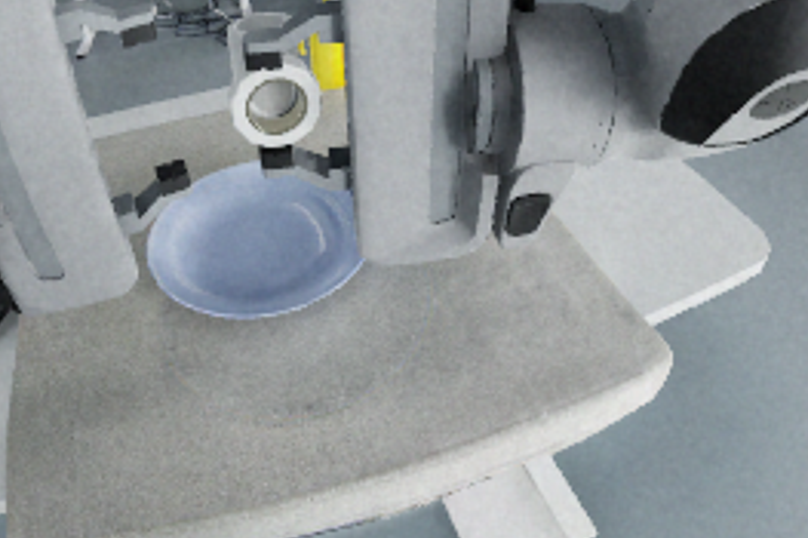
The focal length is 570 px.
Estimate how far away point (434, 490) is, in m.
0.355
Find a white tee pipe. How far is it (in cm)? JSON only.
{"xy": [259, 102], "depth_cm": 28.4}
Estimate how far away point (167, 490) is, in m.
0.309
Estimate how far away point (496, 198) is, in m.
0.307
